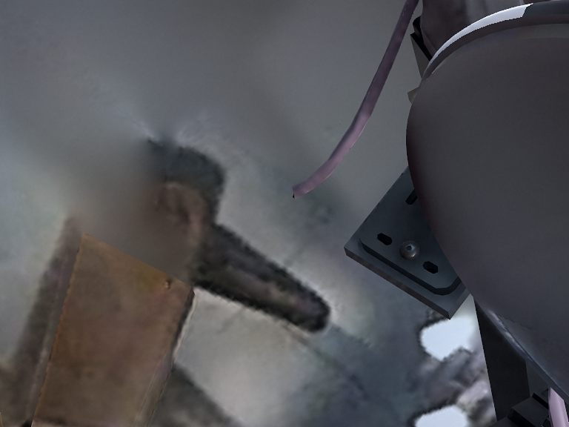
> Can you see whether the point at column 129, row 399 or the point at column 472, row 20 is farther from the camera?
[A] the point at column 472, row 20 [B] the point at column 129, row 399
[B]
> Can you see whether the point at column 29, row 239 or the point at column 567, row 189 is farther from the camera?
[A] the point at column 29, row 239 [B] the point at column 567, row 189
[A]
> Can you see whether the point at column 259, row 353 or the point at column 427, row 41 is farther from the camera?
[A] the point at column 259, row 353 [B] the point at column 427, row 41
[A]
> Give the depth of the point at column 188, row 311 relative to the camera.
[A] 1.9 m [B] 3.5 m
[A]
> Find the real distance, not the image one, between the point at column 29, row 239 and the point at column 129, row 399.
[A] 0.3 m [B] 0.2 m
[A]
